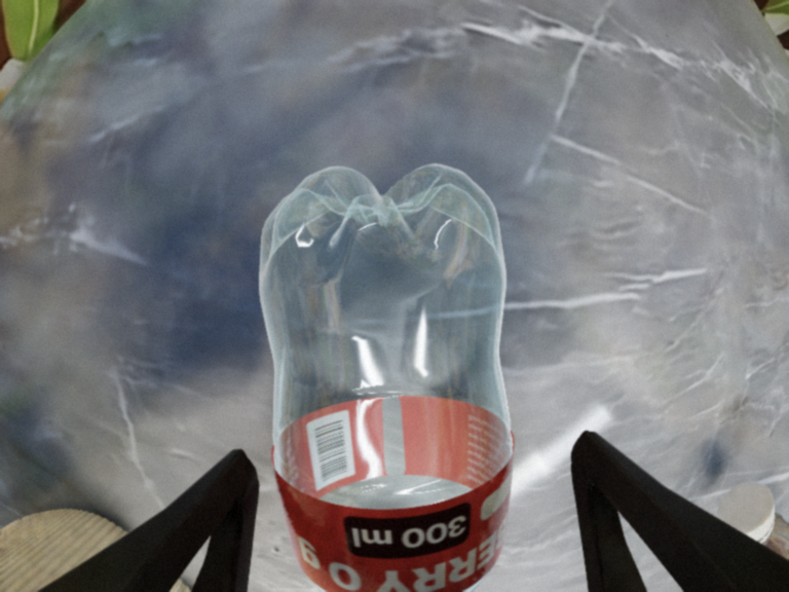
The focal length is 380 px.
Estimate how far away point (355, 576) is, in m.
0.066
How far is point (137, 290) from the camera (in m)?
0.119
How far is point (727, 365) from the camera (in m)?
0.126
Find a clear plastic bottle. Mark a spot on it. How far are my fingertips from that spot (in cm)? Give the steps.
Where the fingertips would meet: pixel (411, 469), depth ≈ 9.6 cm
Clear plastic bottle: pixel (380, 446), depth ≈ 6.4 cm
Ahead = object depth - fingertip depth = 6.4 - 9.6 = -3.2 cm
Right of the fingertips ≈ -0.7 cm
Down from the fingertips ≈ -2.0 cm
Straight-line distance = √(ahead² + right² + down²) = √((-3.2)² + (-0.7)² + (-2.0)²) = 3.8 cm
